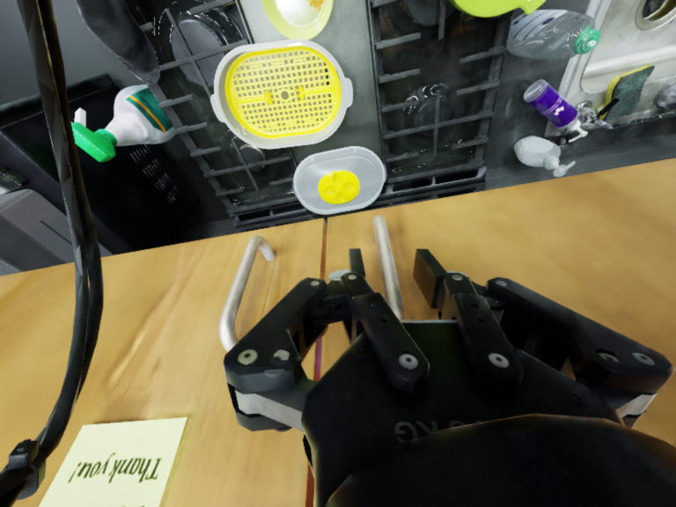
Estimate depth: the purple bottle located at (550, 100). In inches, please. -> 23.3 inches.
How far is the clear dish soap bottle located at (532, 42) from me, looking through this camera in inches? -> 17.8 inches.
Kindly provide the distance between the yellow steamer basket located at (232, 96) and the point at (267, 505). In inches, please. -> 24.6 inches.
depth from camera for the grate located at (504, 22)
In inches, please. -> 18.6 inches.
